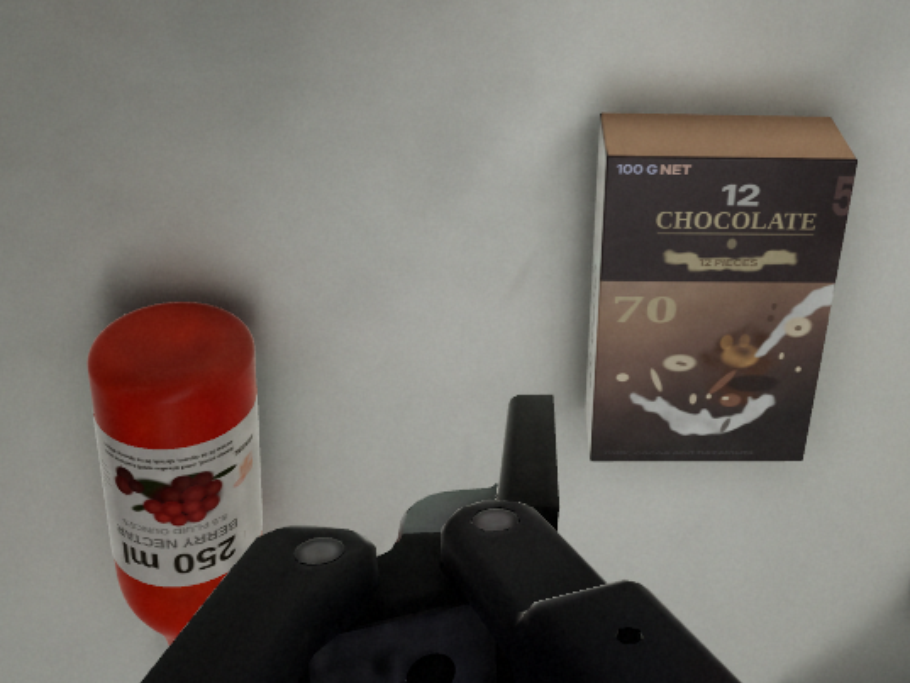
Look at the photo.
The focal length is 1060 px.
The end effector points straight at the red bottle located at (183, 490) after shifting 103mm left and 32mm down.
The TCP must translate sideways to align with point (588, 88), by 21mm left.
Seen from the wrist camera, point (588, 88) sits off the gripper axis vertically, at 47mm up.
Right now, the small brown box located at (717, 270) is 44mm from the gripper tips.
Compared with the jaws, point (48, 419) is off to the left.
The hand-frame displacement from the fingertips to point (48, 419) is 144mm left, 30mm down and 74mm forward.
